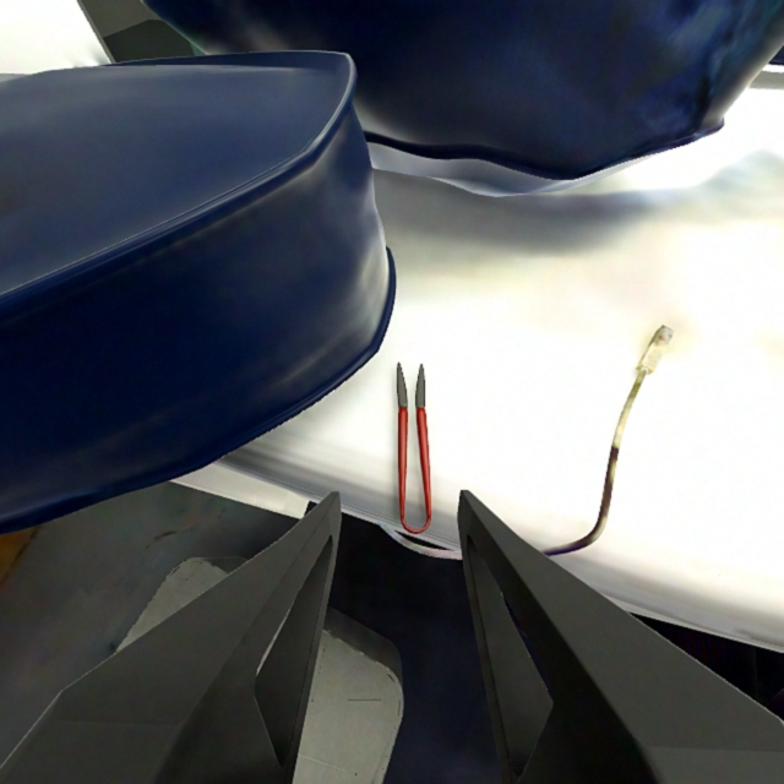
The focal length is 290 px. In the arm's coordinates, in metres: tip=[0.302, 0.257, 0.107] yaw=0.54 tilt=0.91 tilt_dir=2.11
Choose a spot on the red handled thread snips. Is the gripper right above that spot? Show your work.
Red handled thread snips: pixel (402, 444)
Where the gripper would land: (397, 519)
Offset right in the image ~ 0.003 m
Offset up in the image ~ 0.039 m
Image right, in the arm's axes = (cos(yaw), sin(yaw)) = (cos(0.54), sin(0.54)) = (0.858, 0.514)
Image up, in the arm's axes = (-sin(yaw), cos(yaw)) = (-0.514, 0.858)
Move = offset right * image right + offset up * image up = 0.003 * (0.858, 0.514) + 0.039 * (-0.514, 0.858) = (-0.017, 0.035) m
Goal = tip + move = (0.302, 0.257) + (-0.017, 0.035) = (0.285, 0.292) m
Distance to move = sqrt((-0.017)**2 + 0.035**2) = 0.039 m
Lined up (within 0.02 m)? 0.039 >= 0.02, so no
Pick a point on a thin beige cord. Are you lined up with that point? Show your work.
Thin beige cord: pixel (660, 337)
Where the gripper would land: (397, 519)
Offset right in the image ~ 0.185 m
Offset up in the image ~ 0.122 m
Image right, in the arm's axes = (cos(yaw), sin(yaw)) = (cos(0.54), sin(0.54)) = (0.858, 0.514)
Image up, in the arm's axes = (-sin(yaw), cos(yaw)) = (-0.514, 0.858)
Move = offset right * image right + offset up * image up = 0.185 * (0.858, 0.514) + 0.122 * (-0.514, 0.858) = (0.096, 0.200) m
Goal = tip + move = (0.302, 0.257) + (0.096, 0.200) = (0.398, 0.457) m
Distance to move = sqrt(0.096**2 + 0.200**2) = 0.222 m
Lined up (within 0.02 m)? 0.222 >= 0.02, so no
